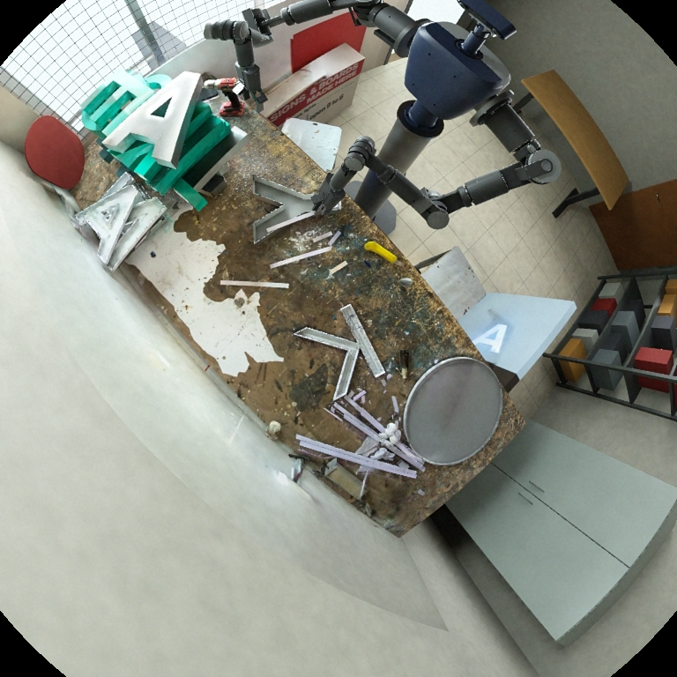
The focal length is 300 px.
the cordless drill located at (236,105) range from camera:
38 in.
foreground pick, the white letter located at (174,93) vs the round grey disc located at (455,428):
The white letter.
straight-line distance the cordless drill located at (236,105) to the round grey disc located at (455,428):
68 in.
